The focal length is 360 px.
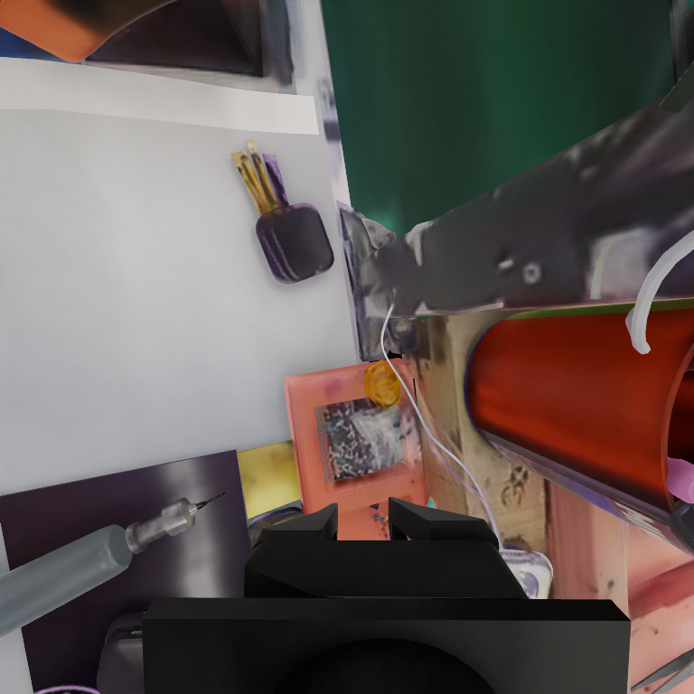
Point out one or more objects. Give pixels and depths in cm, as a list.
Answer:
- silver tweezers (688, 659): 25.1 cm
- amber hexagon (375, 386): 23.5 cm
- grey electric screwdriver (79, 564): 19.3 cm
- dark rounded block (292, 247): 23.6 cm

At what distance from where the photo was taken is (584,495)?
0.155 m

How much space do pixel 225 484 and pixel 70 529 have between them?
9.0cm

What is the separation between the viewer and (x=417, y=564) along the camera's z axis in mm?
95

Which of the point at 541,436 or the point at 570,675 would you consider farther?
the point at 541,436

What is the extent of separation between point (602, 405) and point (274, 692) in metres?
0.131

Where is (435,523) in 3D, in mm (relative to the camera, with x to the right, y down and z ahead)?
(26, 52, 105)

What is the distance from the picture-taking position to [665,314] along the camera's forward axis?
0.128 metres

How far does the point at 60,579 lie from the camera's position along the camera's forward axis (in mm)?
190

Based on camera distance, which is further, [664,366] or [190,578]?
[190,578]

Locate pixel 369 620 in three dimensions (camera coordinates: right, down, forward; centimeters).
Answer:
(0.5, 5.7, 7.5)

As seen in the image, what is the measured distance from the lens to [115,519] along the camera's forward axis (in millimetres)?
223

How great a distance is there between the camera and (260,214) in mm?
236

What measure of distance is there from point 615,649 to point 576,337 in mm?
110

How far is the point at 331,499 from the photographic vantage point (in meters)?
0.236

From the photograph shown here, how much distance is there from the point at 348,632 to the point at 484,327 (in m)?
0.180

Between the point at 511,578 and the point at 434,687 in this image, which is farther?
the point at 511,578

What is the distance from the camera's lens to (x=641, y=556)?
236 mm
